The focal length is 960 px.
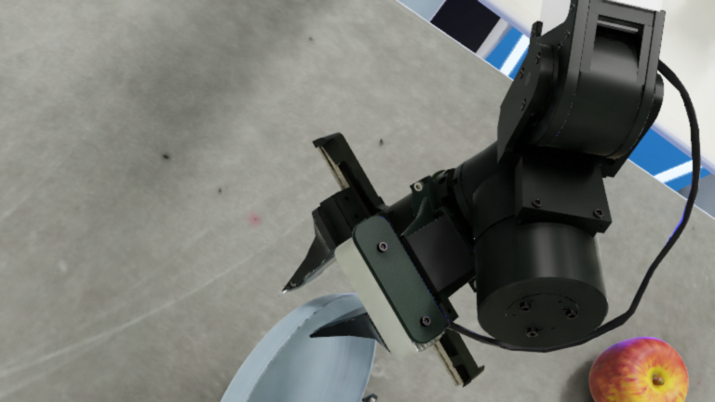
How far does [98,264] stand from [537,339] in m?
0.40

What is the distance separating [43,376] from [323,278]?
22.8cm

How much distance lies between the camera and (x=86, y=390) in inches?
28.42

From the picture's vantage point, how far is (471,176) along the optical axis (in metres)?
0.51

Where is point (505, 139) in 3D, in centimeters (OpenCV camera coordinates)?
(7.4, -3.1, 47.7)

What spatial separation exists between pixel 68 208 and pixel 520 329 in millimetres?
421

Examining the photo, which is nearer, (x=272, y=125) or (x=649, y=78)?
(x=649, y=78)

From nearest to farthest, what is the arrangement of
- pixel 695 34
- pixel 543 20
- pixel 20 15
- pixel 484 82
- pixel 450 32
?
pixel 543 20 → pixel 20 15 → pixel 484 82 → pixel 695 34 → pixel 450 32

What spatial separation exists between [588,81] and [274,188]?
40.2 cm

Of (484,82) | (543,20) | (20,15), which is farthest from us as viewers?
(484,82)

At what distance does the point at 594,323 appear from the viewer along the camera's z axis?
18.52 inches

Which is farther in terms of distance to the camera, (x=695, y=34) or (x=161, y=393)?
(x=695, y=34)

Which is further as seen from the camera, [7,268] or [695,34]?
[695,34]

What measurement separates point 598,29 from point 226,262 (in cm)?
41.0

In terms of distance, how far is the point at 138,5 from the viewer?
816 millimetres

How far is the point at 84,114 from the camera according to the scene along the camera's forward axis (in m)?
0.78

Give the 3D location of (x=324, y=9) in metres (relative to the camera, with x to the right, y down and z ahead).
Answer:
(-0.029, -0.170, 0.854)

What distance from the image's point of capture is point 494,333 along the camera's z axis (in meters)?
0.48

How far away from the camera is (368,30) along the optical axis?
0.86 meters

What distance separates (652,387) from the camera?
2.497 feet

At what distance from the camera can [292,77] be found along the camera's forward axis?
83.0 cm

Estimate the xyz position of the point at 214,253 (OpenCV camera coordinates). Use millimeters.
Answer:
(-115, 42, 772)

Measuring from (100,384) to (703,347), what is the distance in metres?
0.51
